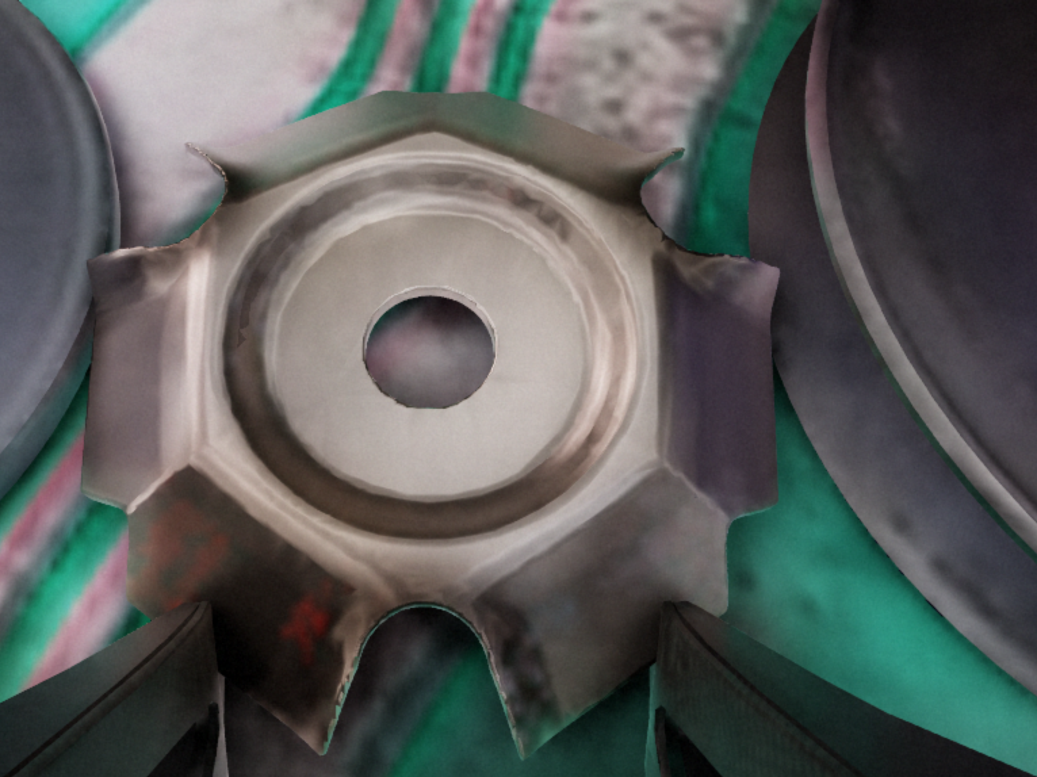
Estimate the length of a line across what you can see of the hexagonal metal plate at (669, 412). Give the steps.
Physical span ≈ 8.3 cm
Edge pixels: (86, 414), (775, 433)
Apparent span = √((775 - 86)² + (433 - 414)²) = 689 px
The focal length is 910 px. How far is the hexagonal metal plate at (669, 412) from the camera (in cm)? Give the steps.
Distance = focal length · physical span / apparent span = 910 · 8.3 / 689 = 11.0 cm
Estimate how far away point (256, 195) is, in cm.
10.9
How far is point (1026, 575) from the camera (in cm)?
10.7
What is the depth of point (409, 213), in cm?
11.3
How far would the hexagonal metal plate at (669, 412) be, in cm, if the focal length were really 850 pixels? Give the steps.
Distance = focal length · physical span / apparent span = 850 · 8.3 / 689 = 10.2 cm
